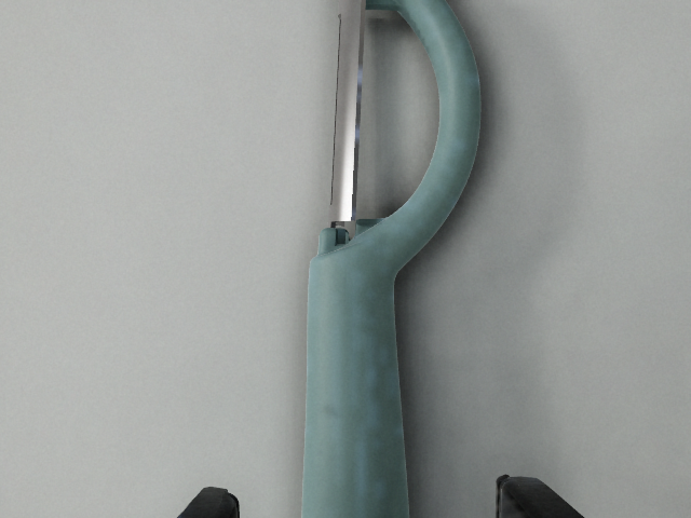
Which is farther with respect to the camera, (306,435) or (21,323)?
(21,323)

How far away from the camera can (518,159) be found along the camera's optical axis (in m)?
0.165

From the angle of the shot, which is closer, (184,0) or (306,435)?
(306,435)

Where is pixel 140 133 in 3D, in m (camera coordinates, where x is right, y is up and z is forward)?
(-0.046, 0.028, 0.172)

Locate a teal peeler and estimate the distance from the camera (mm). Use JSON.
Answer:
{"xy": [337, 467], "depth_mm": 146}

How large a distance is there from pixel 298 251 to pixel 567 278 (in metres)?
0.058

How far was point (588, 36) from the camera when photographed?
0.541ft

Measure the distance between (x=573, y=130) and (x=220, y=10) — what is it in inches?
3.24

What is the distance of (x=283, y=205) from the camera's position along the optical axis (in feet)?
0.554

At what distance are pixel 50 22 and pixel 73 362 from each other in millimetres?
77

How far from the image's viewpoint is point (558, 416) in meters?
0.163

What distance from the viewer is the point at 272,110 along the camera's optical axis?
170 millimetres

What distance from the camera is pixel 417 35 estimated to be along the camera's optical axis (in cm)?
16.3

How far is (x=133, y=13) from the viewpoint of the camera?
0.567ft

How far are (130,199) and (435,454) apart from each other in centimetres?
8.8

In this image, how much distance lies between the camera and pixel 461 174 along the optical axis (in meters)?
0.153

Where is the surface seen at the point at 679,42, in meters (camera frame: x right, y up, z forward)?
(0.071, 0.046, 0.163)
